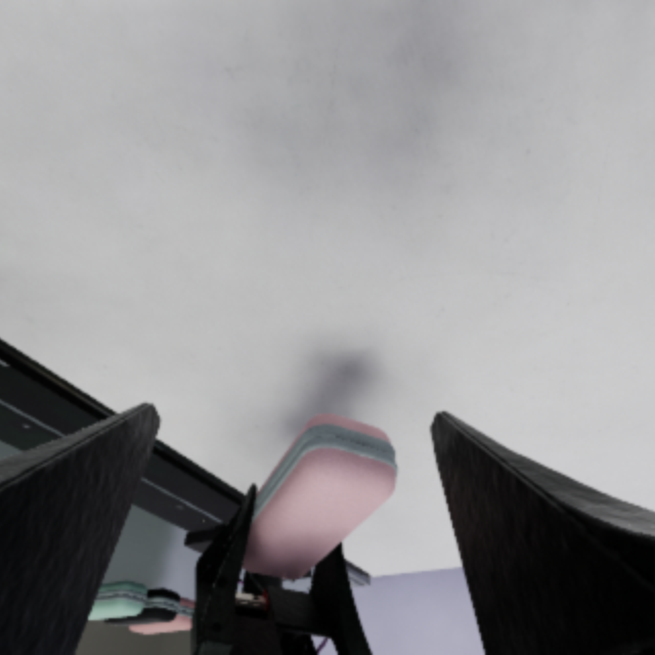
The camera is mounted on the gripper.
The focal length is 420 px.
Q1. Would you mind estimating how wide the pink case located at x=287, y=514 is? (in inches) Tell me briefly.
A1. To fit around the pink case located at x=287, y=514, the fingers should spread 2.9 in.

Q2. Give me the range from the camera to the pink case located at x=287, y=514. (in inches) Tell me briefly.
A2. The estimated depth of the pink case located at x=287, y=514 from the camera is 11.7 in.

